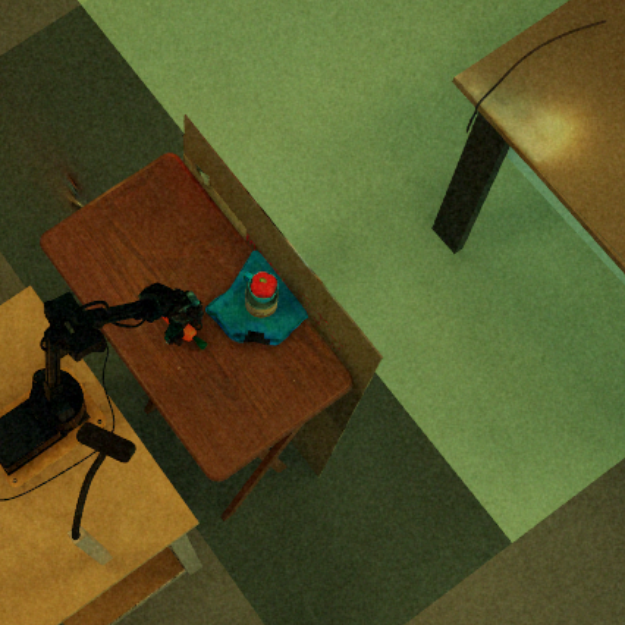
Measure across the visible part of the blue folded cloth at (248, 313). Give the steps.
Real span: about 15.2 cm
Opposite edges: (227, 334), (283, 281)
Apparent span = sqrt((283 - 227)^2 + (334 - 281)^2) = 77 px
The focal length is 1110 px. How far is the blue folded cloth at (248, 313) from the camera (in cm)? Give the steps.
Depth = focal length * real span / apparent span = 1110 * 15.2 / 77 = 219.1 cm
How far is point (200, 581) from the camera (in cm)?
269.0
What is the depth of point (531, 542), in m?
2.674
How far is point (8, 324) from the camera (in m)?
2.177
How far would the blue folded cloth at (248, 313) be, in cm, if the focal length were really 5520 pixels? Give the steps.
Depth = focal length * real span / apparent span = 5520 * 15.2 / 77 = 1089.7 cm
